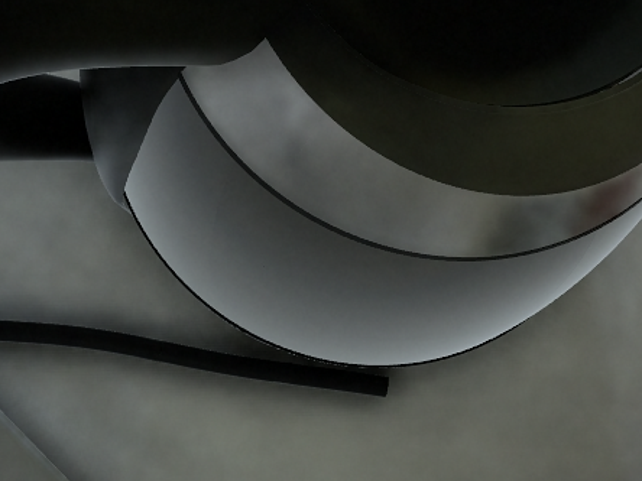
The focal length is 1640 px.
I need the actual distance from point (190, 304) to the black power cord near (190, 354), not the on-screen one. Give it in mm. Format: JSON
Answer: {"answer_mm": 19}
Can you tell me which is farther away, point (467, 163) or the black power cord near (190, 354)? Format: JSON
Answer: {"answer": "black power cord near (190, 354)"}
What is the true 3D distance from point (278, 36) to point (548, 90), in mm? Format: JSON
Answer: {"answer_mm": 55}
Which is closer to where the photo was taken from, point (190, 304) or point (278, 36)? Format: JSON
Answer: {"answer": "point (278, 36)"}
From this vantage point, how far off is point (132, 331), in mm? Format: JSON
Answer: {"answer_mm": 520}
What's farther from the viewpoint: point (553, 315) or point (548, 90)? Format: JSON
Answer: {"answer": "point (553, 315)"}
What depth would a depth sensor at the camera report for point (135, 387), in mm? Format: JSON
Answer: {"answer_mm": 517}
